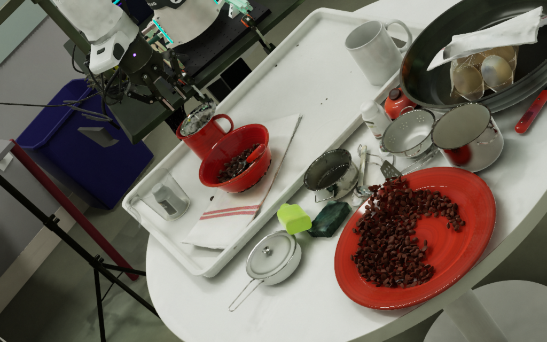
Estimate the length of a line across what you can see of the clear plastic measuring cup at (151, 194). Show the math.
Real size ≈ 9.4 cm
Edges: (144, 179), (165, 220)
Size in the image = √((165 − 144)² + (220 − 179)²) = 46 px
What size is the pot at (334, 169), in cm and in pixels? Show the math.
Real size ≈ 8.9 cm
Edges: (310, 190), (353, 161)
Size in the image = √((353 − 310)² + (190 − 161)²) = 52 px
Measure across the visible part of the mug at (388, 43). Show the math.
Real size ≈ 12.1 cm
Edges: (356, 65), (409, 29)
Size in the image = √((409 − 356)² + (65 − 29)²) = 64 px
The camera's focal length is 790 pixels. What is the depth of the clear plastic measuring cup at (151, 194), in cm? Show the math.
Depth = focal length × real size / size in the image = 790 × 9.4 / 46 = 161.4 cm
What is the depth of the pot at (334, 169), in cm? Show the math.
Depth = focal length × real size / size in the image = 790 × 8.9 / 52 = 135.2 cm
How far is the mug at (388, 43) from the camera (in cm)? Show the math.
Depth = focal length × real size / size in the image = 790 × 12.1 / 64 = 149.4 cm
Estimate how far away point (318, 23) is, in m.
1.842
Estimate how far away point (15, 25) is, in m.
3.342
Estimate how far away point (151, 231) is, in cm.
157.1
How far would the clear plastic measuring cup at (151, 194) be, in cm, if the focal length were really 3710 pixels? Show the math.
Depth = focal length × real size / size in the image = 3710 × 9.4 / 46 = 758.1 cm
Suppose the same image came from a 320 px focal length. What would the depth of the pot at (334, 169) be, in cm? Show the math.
Depth = focal length × real size / size in the image = 320 × 8.9 / 52 = 54.8 cm
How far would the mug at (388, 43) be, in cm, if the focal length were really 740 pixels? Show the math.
Depth = focal length × real size / size in the image = 740 × 12.1 / 64 = 139.9 cm
